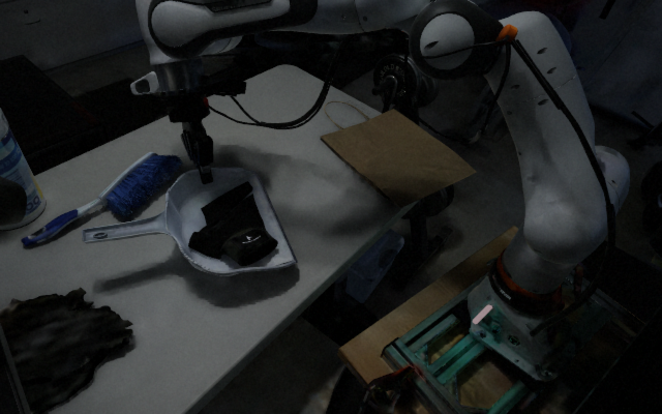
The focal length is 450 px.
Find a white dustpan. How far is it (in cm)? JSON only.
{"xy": [183, 211], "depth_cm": 85.1}
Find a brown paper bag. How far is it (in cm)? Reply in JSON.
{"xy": [409, 174], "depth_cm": 104.7}
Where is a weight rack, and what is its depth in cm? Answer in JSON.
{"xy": [418, 226], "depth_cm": 183.2}
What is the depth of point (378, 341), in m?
0.920
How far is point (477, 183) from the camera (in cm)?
244.7
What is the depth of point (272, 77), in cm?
130.6
